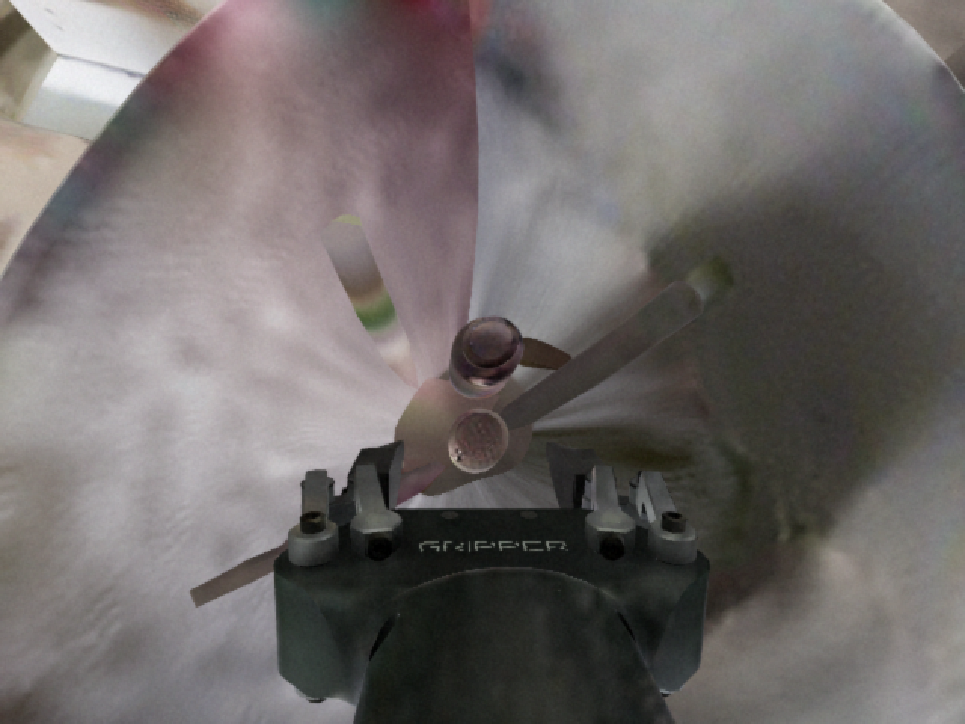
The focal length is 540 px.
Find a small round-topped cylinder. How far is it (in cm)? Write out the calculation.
Pixel: (483, 450)
Opposite edges: (477, 409), (477, 472)
Size in pixels = 472 − 409 = 63 px
Physical size ≈ 2.6 cm
Depth = focal length × physical size ÷ size in pixels = 540 × 2.6 ÷ 63 = 22.3 cm
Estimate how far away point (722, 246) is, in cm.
24.4
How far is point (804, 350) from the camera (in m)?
0.217
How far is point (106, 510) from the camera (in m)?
0.166
